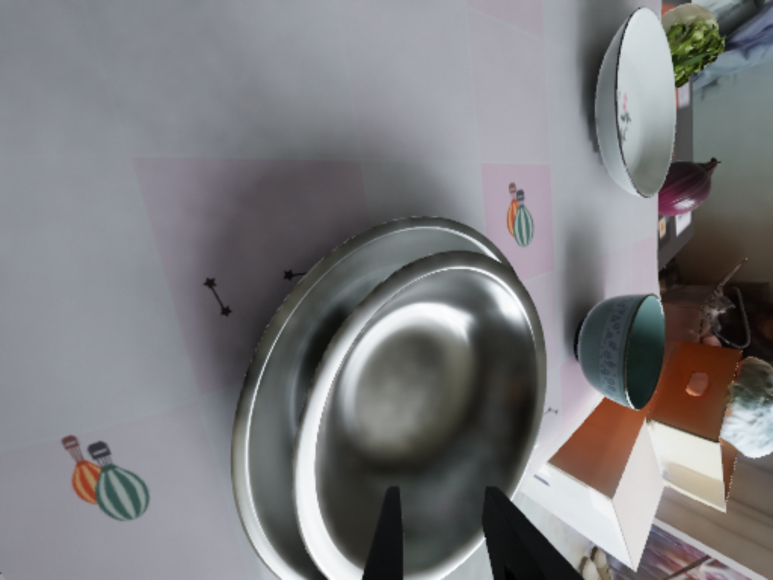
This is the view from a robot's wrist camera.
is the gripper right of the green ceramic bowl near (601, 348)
nope
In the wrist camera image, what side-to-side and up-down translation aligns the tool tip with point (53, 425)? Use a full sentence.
To face point (53, 425) head-on, the hand should translate 13.7 cm to the left and 0.3 cm up.
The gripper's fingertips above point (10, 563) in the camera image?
Yep.
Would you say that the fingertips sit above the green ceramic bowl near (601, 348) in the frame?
Nope.
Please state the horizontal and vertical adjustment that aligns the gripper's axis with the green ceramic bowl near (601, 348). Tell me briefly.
Move 17.9 cm to the right and 4.2 cm down.
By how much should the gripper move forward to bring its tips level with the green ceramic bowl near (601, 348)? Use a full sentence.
Only counting the approach direction, the green ceramic bowl near (601, 348) is forward of the fingertip plane by 17.3 cm.
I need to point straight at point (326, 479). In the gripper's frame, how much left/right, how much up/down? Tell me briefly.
It's 4.0 cm to the left and 2.8 cm down.
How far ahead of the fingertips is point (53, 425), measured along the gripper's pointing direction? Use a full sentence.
Along the gripper's pointing direction, point (53, 425) lies ahead of the fingertips by 2.7 cm.
